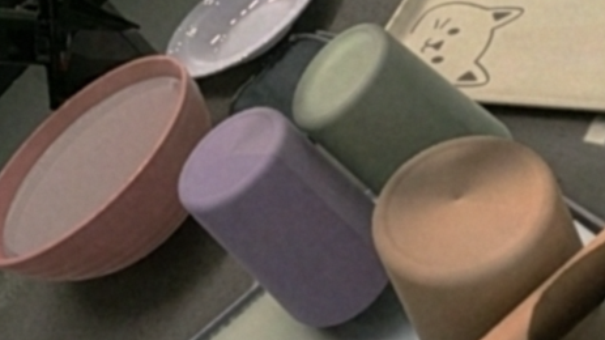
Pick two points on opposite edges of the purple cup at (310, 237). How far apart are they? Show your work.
Actual span: about 12.8 cm
Edge pixels: (207, 134), (373, 300)
Apparent span = sqrt((373 - 207)^2 + (300 - 134)^2) = 235 px
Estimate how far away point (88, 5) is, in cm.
58.4
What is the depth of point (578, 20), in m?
0.423
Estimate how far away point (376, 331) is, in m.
0.320
